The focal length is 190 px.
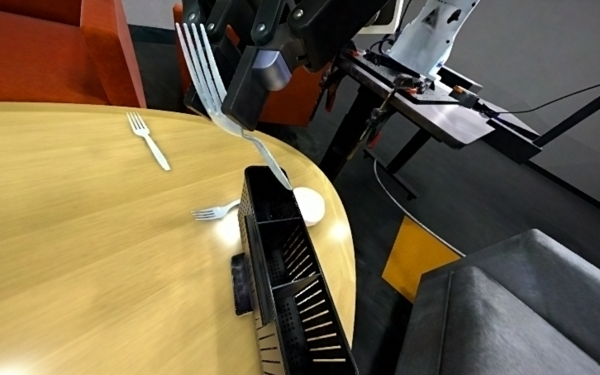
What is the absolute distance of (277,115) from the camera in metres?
1.262

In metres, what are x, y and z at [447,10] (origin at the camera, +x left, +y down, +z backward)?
(-0.361, -0.432, -0.460)

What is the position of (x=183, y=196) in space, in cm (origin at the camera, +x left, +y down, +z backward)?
(20.5, 1.6, -33.0)

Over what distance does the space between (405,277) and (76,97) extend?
5.004 feet

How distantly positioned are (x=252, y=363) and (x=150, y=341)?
0.117 m

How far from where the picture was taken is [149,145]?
366 millimetres

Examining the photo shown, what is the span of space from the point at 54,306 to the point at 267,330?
0.759ft

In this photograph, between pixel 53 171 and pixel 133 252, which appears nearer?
pixel 133 252

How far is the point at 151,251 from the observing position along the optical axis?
0.858 feet

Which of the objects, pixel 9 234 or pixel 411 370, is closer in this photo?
pixel 9 234

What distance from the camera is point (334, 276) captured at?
321mm

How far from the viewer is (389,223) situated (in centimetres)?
128.0

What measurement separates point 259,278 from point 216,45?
199mm

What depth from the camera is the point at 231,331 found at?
232mm

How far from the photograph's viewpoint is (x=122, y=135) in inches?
14.66

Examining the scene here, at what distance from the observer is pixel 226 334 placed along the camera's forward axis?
22.8 centimetres

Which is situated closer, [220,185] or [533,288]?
[220,185]
